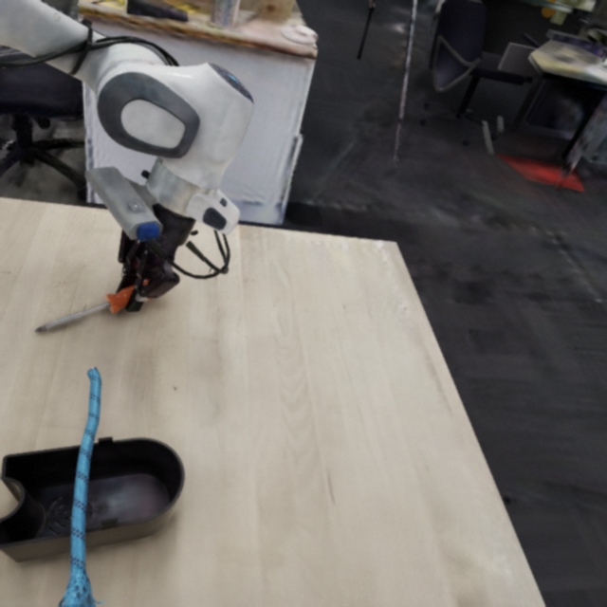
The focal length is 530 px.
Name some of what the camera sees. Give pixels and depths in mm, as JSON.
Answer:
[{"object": "orange screwdriver", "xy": [119, 300], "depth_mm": 771}, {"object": "blue rope", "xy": [71, 597], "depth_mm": 451}]

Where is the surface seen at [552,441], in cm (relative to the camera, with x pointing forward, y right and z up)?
(194.3, 91.7, -50.8)

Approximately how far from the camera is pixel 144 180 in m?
2.19

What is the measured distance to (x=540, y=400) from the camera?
6.835 feet

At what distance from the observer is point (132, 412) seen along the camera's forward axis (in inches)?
26.39

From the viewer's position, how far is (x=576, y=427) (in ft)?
6.63

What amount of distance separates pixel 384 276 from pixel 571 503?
1.28 meters

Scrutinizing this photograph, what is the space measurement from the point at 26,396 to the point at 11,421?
1.44 inches

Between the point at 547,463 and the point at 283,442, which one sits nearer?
the point at 283,442

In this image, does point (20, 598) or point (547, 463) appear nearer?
point (20, 598)

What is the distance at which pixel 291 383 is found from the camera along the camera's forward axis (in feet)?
2.50

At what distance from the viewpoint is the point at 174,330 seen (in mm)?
785

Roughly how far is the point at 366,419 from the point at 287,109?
1605 mm

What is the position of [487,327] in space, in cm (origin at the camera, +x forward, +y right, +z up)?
(234.4, 81.5, -10.7)

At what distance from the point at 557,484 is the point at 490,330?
728mm

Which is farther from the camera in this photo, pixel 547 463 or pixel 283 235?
pixel 547 463

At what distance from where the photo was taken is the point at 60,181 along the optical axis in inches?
95.26

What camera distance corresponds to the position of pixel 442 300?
7.929ft
